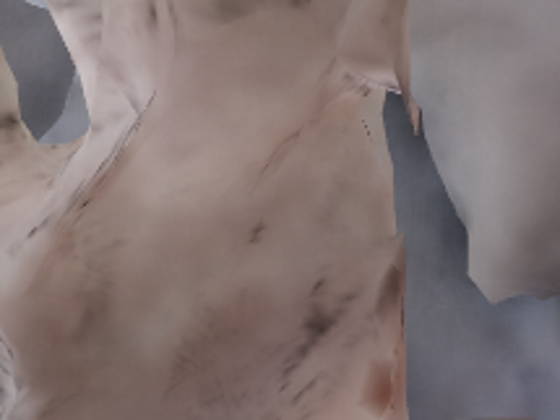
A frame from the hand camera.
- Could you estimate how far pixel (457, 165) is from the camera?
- 21.6 centimetres.
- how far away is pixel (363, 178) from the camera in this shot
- 17.3 centimetres.
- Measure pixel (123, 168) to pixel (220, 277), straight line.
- 1.8 centimetres.
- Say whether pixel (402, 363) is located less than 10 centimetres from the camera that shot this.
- No.
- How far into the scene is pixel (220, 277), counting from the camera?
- 16.7 centimetres.
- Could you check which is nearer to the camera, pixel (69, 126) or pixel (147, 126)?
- Pixel (147, 126).
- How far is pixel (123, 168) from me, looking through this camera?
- 15.7 centimetres.
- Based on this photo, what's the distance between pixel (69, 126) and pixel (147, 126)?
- 7.6 centimetres.
